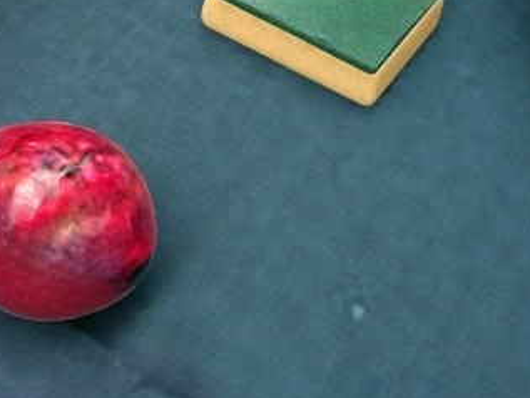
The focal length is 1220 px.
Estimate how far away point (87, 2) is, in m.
0.59
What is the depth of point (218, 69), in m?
0.57
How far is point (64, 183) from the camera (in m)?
0.44
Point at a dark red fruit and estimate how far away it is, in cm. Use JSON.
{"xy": [74, 199], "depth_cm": 43.7}
